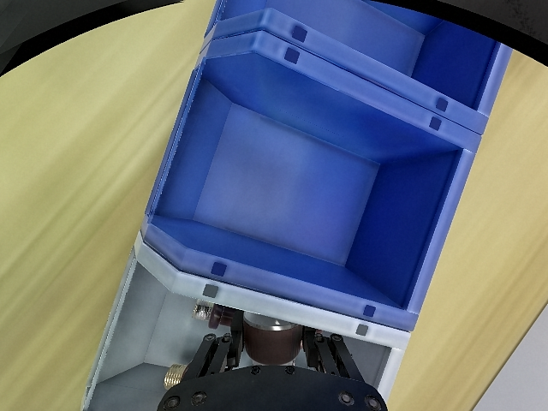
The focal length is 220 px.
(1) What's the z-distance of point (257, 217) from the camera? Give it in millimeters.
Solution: 187
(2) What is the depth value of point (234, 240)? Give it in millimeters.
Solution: 157
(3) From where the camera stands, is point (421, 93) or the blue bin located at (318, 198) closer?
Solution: point (421, 93)
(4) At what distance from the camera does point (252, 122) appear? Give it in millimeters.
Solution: 181
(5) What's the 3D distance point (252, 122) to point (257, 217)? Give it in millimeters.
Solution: 79
